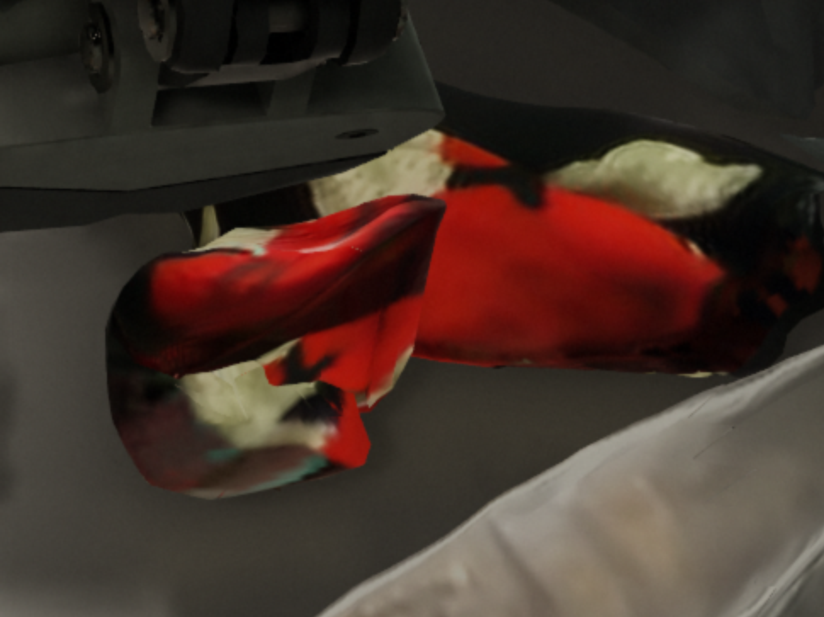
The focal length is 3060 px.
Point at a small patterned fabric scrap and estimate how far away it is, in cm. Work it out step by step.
Pixel: (189, 369)
Endpoints: (107, 391), (417, 325)
Apparent size = √((417 - 107)² + (391 - 325)²) = 317 px
Actual size ≈ 4.5 cm
Depth = focal length × actual size / apparent size = 3060 × 4.5 / 317 = 43.4 cm
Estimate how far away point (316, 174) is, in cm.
34.1
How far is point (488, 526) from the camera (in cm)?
25.4
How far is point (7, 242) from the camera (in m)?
0.460
